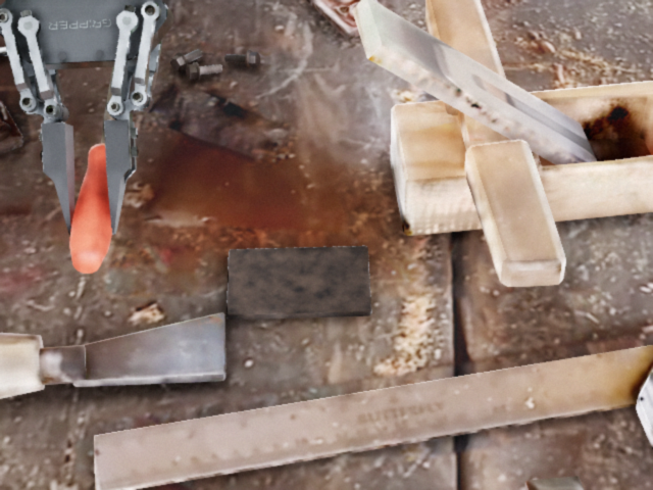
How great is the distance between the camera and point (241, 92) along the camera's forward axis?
1007mm

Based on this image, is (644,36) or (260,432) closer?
(260,432)

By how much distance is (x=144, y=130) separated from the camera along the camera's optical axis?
0.98m

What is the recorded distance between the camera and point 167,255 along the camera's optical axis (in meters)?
0.91

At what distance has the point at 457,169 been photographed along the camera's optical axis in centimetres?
88.9

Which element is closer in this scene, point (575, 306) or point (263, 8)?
point (575, 306)

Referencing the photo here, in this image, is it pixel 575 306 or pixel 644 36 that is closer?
pixel 575 306

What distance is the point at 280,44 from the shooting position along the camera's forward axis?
1041 mm

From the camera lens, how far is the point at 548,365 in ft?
2.75

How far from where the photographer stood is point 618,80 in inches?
39.77

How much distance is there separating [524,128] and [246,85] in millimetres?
217

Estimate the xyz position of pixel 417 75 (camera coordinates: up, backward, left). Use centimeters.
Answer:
(9.3, -83.5, -5.0)

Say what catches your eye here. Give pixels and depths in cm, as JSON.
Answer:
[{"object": "wooden hand plane", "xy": [495, 144], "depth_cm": 87.1}, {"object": "wood handled chisel", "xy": [118, 357], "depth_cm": 83.1}, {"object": "ruler", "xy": [559, 389], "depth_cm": 82.8}, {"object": "dark rectangular slab", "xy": [279, 276], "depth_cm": 88.5}, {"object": "small steel screws", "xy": [191, 71], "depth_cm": 100.7}, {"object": "small steel screw", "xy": [251, 56], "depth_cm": 101.6}]

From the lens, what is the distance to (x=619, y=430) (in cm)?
81.2

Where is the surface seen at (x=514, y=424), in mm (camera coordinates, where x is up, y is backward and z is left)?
(-95, -812, -100)

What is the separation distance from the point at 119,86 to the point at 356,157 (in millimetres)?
209

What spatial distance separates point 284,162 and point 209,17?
0.517ft

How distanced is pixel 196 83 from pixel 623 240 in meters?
0.30
